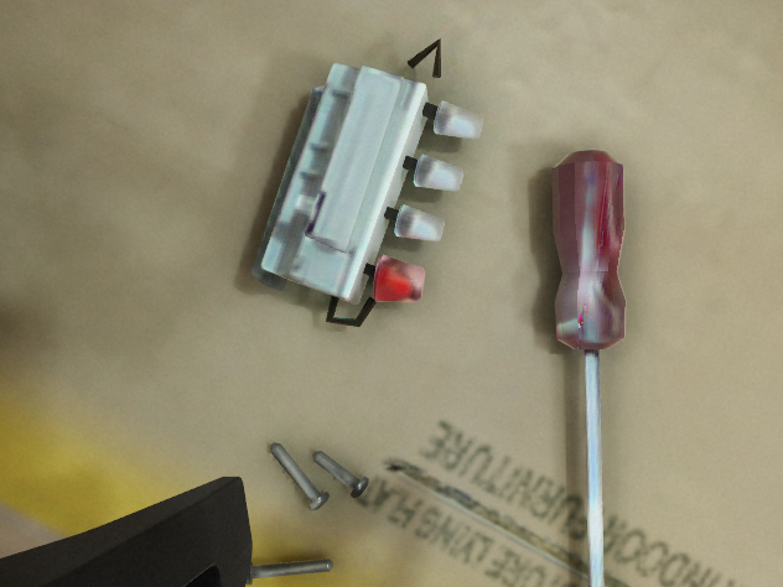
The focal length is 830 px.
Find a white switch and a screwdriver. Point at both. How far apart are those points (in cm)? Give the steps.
White switch: at (357, 114), depth ≈ 21.9 cm
Screwdriver: at (585, 292), depth ≈ 23.2 cm
Difference in the image plane ≈ 7.7 cm
Depth difference = 23.2 − 21.9 = 1.3 cm
Total distance = √(difference in the image plane² + depth difference²) = √(7.7² + 1.3²) = 7.8 cm
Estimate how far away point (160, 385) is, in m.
0.247
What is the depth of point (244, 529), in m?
0.126
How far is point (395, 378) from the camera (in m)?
0.250
